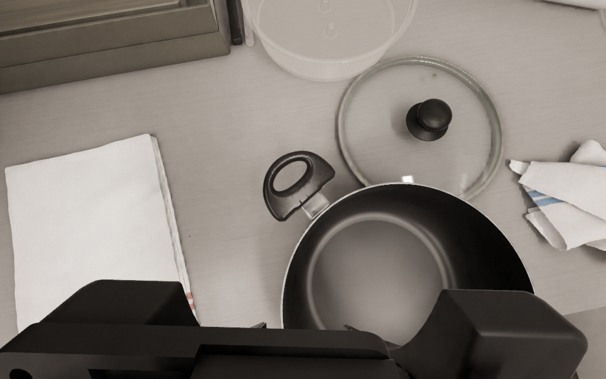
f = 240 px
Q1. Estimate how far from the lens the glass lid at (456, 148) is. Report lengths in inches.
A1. Roughly 13.2 inches.

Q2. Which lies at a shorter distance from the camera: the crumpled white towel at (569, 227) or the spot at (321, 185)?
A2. I'd say the spot at (321, 185).

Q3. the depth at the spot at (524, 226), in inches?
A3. Roughly 13.5 inches from the viewpoint.

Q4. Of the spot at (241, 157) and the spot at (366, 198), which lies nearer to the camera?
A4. The spot at (366, 198).

